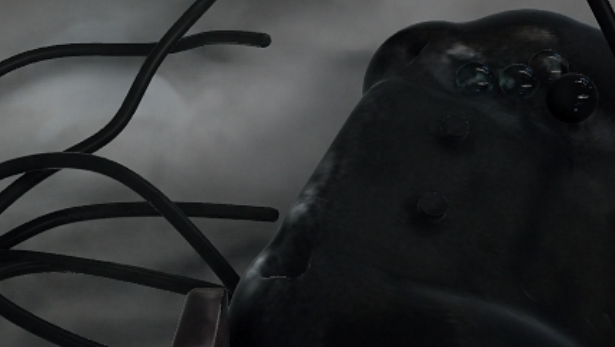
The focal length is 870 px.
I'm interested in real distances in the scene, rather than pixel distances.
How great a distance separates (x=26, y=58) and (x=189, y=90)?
0.048 meters

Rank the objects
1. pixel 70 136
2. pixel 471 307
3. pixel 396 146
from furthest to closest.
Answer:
1. pixel 70 136
2. pixel 396 146
3. pixel 471 307

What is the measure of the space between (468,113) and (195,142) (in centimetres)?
8.5

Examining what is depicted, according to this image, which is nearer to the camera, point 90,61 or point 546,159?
point 546,159

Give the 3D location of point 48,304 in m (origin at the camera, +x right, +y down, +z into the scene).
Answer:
(-0.065, 0.033, 0.216)

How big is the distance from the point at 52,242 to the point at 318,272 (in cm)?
9.9

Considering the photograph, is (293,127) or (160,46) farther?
(293,127)

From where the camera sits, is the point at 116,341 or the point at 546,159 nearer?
the point at 546,159

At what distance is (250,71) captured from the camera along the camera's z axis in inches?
9.97

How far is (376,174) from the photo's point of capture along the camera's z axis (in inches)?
6.88

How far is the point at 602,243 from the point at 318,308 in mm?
60

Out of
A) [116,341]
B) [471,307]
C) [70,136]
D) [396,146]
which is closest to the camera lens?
[471,307]

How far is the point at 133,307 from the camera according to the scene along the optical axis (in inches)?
8.52

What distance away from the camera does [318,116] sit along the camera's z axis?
0.246 m

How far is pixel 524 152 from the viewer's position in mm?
181

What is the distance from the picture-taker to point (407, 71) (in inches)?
7.81

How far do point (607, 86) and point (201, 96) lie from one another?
111 mm

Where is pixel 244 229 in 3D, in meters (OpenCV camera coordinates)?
(-0.017, 0.015, 0.228)

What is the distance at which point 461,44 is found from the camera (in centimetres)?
20.2

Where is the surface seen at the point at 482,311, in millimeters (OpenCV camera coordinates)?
(29, 23, 145)

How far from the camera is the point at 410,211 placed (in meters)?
0.168

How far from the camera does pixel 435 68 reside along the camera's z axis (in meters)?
0.198

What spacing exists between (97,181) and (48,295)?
34mm
